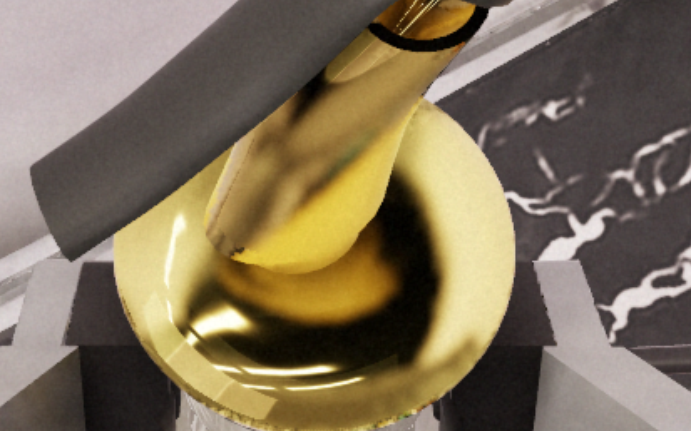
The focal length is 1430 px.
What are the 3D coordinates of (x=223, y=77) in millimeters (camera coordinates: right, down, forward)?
(-8, -9, 93)

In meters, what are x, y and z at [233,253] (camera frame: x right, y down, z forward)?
(-0.009, 0.003, 0.114)

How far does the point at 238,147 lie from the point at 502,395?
44 millimetres

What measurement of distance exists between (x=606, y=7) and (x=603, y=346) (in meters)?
0.507

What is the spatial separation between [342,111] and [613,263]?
0.486 meters

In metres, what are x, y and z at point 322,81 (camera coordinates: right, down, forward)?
(-0.002, -0.009, 0.098)

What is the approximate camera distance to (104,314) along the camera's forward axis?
137 mm

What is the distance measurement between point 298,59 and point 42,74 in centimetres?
44.6

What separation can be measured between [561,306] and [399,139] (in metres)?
0.041

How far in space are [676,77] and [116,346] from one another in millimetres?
507

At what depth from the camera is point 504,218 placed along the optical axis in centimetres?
12.6

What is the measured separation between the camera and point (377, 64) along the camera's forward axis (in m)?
0.096

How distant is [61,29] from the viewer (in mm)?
504

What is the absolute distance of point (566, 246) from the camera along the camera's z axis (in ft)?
1.884

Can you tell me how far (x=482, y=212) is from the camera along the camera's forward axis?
0.124 meters

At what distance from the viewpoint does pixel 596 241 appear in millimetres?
576

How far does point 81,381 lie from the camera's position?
0.134 metres

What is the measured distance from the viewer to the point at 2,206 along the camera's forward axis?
583 millimetres
